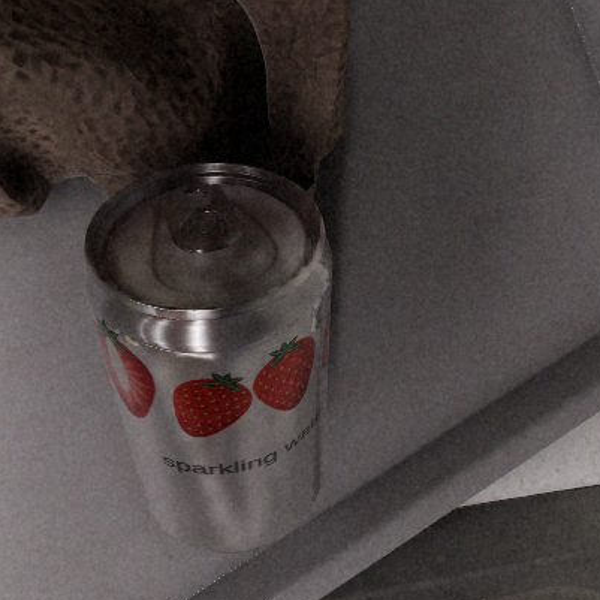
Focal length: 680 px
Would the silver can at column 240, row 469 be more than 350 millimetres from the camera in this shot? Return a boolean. false
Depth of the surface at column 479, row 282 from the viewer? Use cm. 25.6
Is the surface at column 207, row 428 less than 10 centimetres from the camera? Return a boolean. false
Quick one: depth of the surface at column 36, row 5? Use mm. 158
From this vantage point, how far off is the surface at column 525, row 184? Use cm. 25.2
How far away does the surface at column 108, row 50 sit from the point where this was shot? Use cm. 15.8
